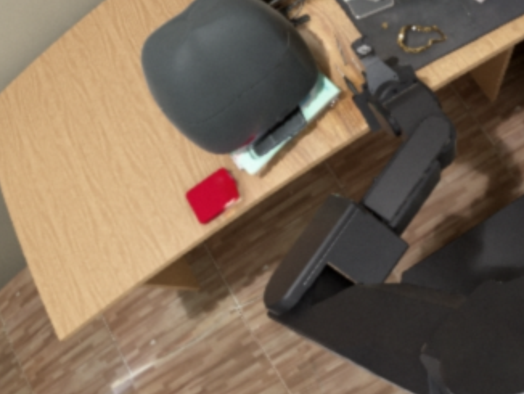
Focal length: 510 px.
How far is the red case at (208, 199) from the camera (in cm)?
87.3
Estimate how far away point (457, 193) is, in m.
1.554
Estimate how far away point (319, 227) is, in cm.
62.1
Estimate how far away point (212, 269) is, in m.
1.671
